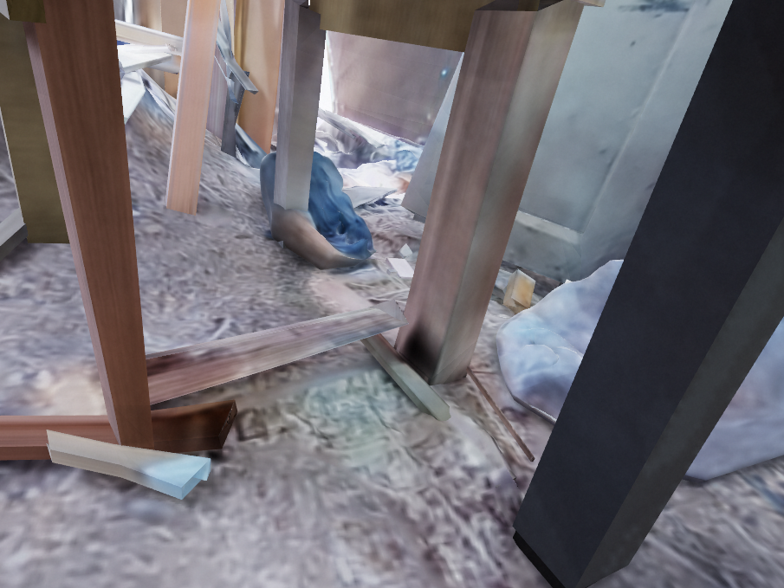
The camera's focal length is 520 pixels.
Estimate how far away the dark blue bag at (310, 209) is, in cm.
81.4
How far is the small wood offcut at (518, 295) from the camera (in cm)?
71.0
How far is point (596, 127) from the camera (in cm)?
68.0
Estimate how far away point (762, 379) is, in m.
0.491
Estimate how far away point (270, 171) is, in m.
0.792
